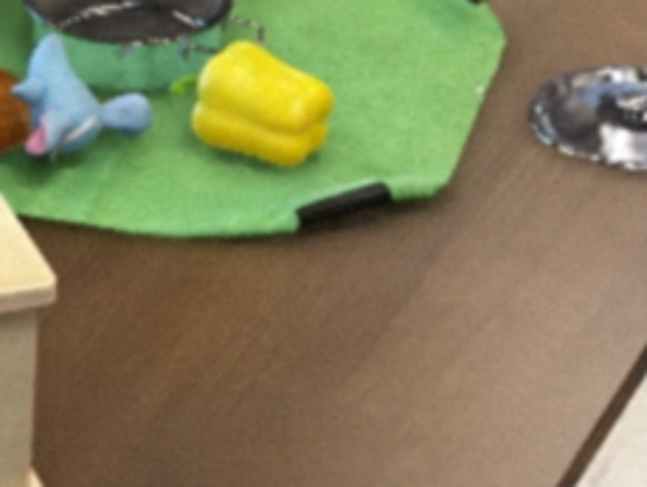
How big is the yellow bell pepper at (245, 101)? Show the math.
True size ≈ 6.9 cm
Endpoints: (194, 73), (323, 144)
Size in the image = sqrt((323 - 194)^2 + (144 - 73)^2) = 147 px
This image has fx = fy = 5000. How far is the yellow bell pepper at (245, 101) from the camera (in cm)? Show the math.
Depth = focal length * true size / size in the image = 5000 * 6.9 / 147 = 234.7 cm
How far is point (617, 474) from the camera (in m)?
3.37
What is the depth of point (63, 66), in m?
2.28
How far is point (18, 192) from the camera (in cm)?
224.7
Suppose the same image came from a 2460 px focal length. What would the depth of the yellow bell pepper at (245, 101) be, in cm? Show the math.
Depth = focal length * true size / size in the image = 2460 * 6.9 / 147 = 115.5 cm
